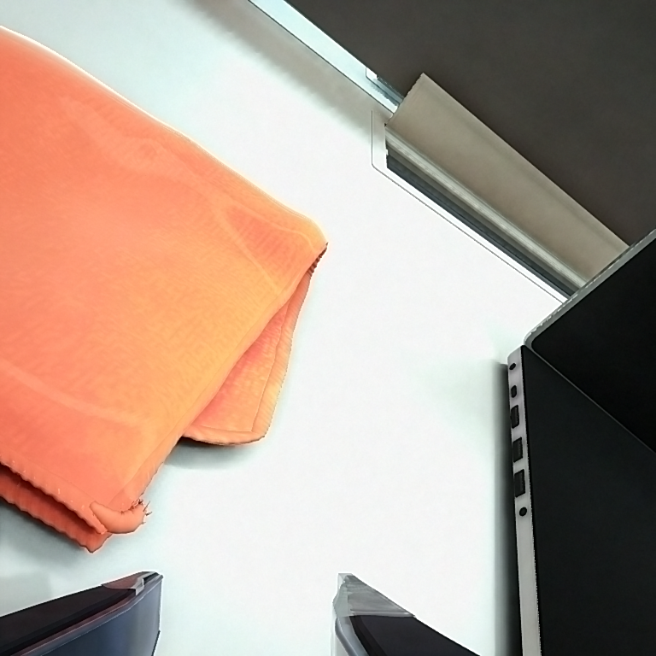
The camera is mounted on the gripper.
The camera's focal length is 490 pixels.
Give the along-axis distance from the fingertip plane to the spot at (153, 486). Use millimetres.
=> 52 millimetres.
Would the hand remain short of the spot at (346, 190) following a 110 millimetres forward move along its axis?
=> Yes.
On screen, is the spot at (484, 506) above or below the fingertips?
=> Above.
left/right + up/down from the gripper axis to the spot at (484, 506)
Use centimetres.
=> 8.1 centimetres to the right, then 2.4 centimetres down.
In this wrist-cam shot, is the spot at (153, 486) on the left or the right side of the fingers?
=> Left.
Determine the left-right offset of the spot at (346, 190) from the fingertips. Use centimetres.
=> 2.5 centimetres to the right.
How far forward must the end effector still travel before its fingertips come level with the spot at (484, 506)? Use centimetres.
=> 13.2 centimetres.
